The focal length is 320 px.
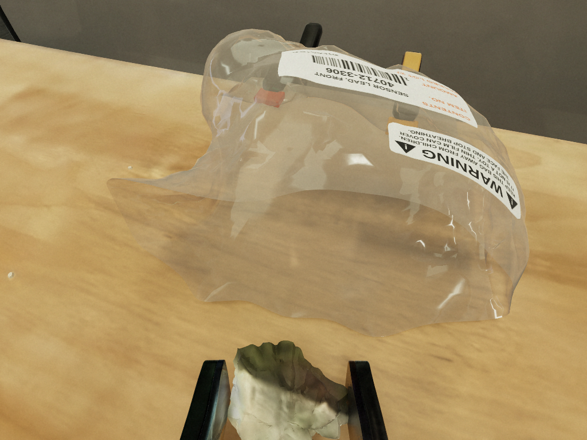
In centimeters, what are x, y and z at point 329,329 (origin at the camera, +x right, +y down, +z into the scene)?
(2.0, 6.2, 18.2)

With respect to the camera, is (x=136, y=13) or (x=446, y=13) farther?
(x=136, y=13)

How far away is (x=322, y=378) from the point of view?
11.2cm

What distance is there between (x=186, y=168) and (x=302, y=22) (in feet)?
1.410

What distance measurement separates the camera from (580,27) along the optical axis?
0.426 meters

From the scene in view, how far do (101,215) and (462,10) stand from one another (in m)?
0.530

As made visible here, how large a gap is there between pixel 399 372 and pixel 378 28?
52.7cm

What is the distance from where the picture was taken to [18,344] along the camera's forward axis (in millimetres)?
180

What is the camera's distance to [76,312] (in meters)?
0.190

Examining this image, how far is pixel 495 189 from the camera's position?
152mm

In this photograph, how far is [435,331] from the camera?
18.1 centimetres

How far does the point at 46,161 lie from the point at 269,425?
28.4cm

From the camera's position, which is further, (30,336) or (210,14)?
(210,14)

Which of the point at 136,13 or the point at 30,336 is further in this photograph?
the point at 136,13

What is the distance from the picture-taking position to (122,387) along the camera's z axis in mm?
166

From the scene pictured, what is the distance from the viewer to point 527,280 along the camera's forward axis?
0.652 ft

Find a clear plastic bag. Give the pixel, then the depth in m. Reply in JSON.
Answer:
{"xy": [379, 153], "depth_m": 0.144}

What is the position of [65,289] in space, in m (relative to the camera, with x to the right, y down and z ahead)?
(-0.140, 0.043, 0.200)
